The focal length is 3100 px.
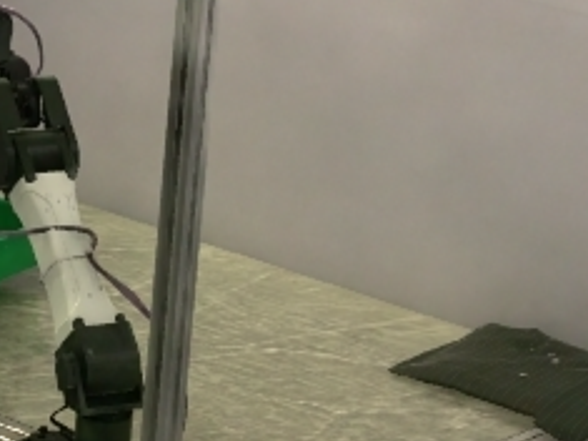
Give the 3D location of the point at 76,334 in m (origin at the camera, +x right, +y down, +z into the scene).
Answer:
(-0.235, 0.123, 3.355)

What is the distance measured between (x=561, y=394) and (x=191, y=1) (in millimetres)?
1049

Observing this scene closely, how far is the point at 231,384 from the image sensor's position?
372.7 centimetres

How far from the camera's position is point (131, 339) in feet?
11.084

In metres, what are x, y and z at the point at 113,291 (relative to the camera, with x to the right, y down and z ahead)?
(-0.233, 0.092, 4.023)

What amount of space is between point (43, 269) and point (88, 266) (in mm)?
54

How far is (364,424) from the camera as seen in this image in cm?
363.7

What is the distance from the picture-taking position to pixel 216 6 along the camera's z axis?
2851mm

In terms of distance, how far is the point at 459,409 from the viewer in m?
3.717

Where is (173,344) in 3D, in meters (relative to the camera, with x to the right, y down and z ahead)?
(-0.113, 0.117, 2.928)

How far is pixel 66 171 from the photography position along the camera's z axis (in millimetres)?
3460

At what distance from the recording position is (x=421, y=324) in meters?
4.013

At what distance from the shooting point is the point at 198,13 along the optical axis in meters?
2.836

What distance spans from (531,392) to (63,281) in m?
0.653

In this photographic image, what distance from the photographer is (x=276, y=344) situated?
3883 millimetres

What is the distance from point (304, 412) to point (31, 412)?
1.065ft
